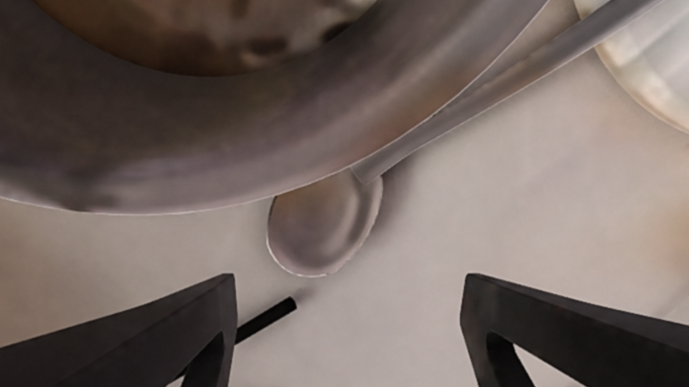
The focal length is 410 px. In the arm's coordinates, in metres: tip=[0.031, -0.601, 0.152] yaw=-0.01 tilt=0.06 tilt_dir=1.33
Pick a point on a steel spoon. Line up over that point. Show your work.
Steel spoon: at (304, 248)
Where the gripper would land: (333, 211)
Error right in the picture ≈ -0.011 m
Error up in the picture ≈ -0.013 m
Picture right, in the arm's axes = (cos(yaw), sin(yaw)) = (cos(-0.01), sin(-0.01)) = (1.000, -0.010)
Picture up, in the arm's axes = (-sin(yaw), cos(yaw)) = (0.010, 1.000)
Move = error right * picture right + error up * picture up = -0.011 * (1.000, -0.010) + (-0.013) * (0.010, 1.000) = (-0.011, -0.013) m
Target = tip + move = (0.031, -0.601) + (-0.011, -0.013) = (0.020, -0.614) m
Distance to move = sqrt((-0.011)^2 + (-0.013)^2) = 0.017 m
Lined up before the move (within 0.02 m)? 0.017 < 0.02, so yes
